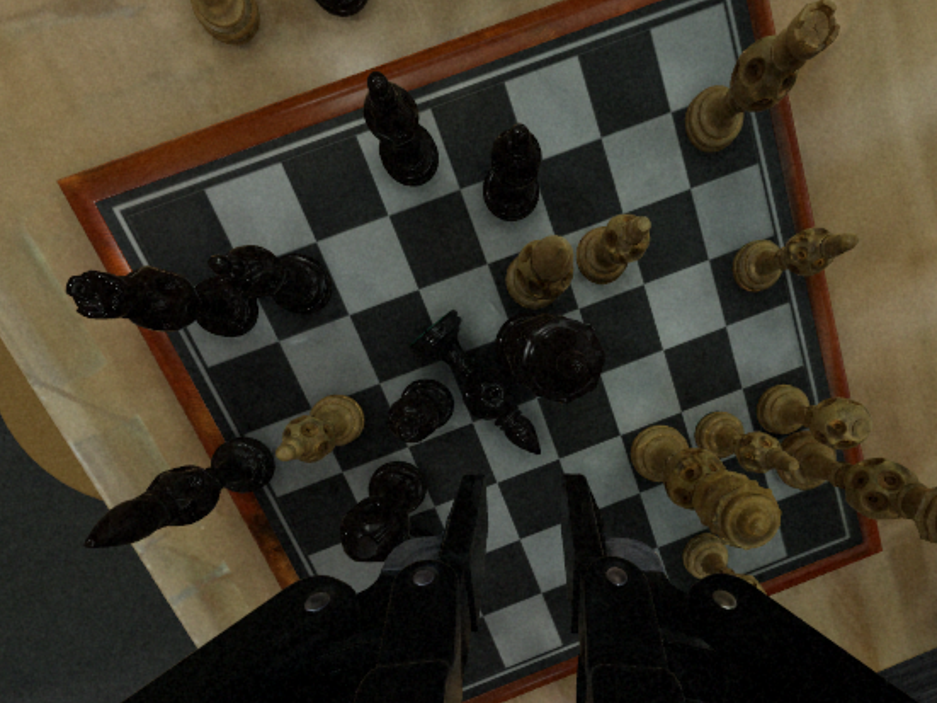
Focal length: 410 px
By my estimate, the spot at (16, 43) is 21 cm from the camera.
In gripper coordinates, the offset from the fingertips to the spot at (407, 518) is 5 cm left, 4 cm down and 5 cm forward.
For the fingers to line up with the light wooden chess pawn at (313, 434), the hand should shift 9 cm left.
Laterally, the spot at (829, 411) lies away from the gripper tips by 15 cm right.
In gripper coordinates, the vertical delta from the gripper's pointing axis to the spot at (16, 43) is 17 cm up.
